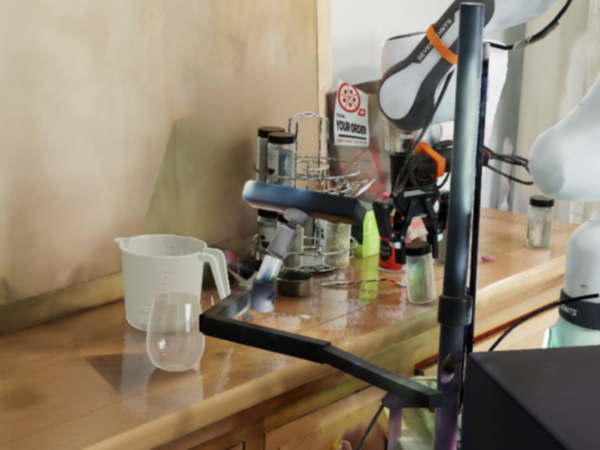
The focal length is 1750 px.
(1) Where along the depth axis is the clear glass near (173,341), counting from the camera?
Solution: about 7.7ft
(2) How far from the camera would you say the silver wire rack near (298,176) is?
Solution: about 9.7ft
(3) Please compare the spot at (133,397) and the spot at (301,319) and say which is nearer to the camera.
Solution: the spot at (133,397)
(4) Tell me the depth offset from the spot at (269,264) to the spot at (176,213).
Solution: about 1.4ft
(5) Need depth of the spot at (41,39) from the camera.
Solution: about 8.2ft
